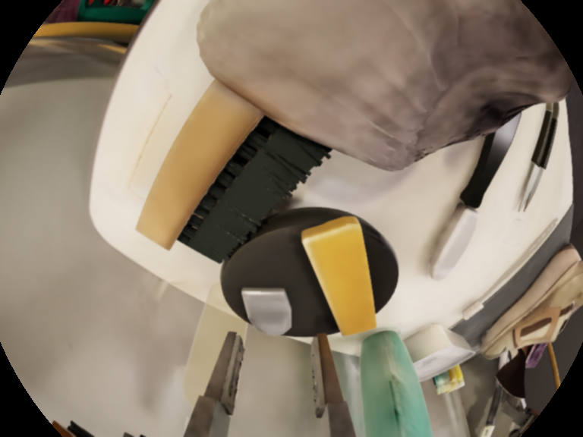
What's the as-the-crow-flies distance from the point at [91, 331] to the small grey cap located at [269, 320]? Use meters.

I'd say 0.135 m.

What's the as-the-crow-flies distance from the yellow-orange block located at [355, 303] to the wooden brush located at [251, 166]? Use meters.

I'd say 0.084 m.

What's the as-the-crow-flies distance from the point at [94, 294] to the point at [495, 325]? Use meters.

I'd say 0.547 m.

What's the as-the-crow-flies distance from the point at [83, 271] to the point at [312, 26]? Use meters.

I'd say 0.209 m.

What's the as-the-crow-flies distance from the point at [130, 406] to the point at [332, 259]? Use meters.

I'd say 0.166 m.

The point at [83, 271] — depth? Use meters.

Approximately 0.116 m.

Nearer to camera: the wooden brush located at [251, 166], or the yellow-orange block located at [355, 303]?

It's the wooden brush.

